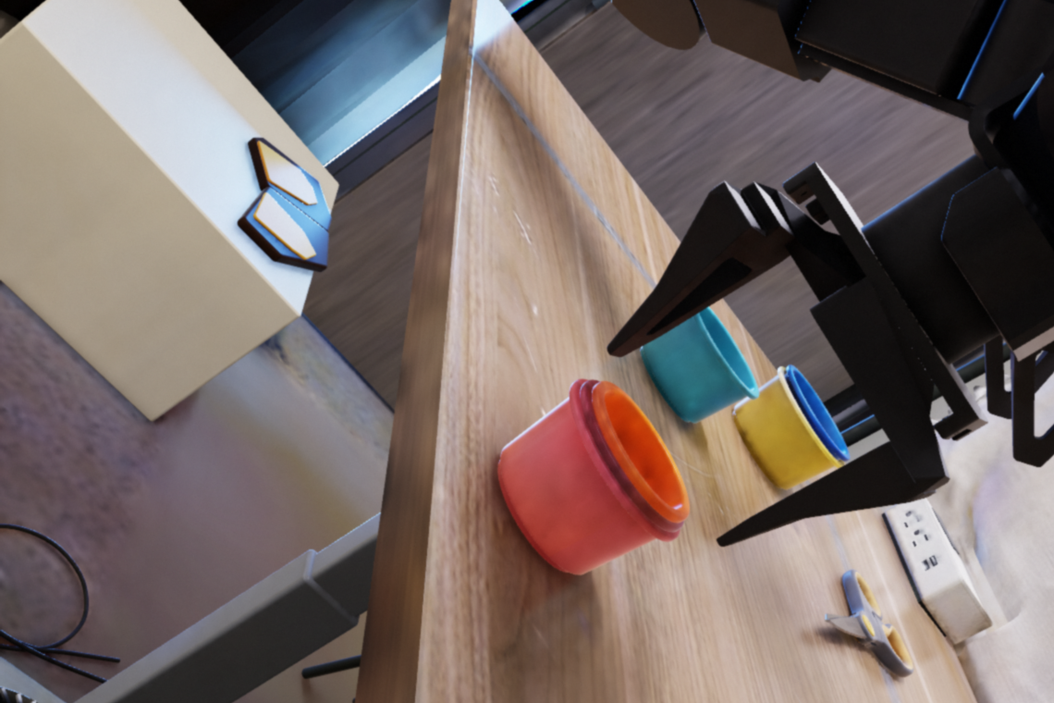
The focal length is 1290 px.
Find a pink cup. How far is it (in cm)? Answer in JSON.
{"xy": [571, 516], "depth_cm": 45.8}
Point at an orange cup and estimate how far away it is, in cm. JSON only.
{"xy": [670, 501], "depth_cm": 49.0}
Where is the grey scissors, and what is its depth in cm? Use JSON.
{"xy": [859, 595], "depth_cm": 90.2}
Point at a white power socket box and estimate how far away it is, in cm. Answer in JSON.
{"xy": [960, 595], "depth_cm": 119.0}
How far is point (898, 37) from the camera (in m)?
0.686
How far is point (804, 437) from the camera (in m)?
0.889
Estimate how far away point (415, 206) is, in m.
2.405
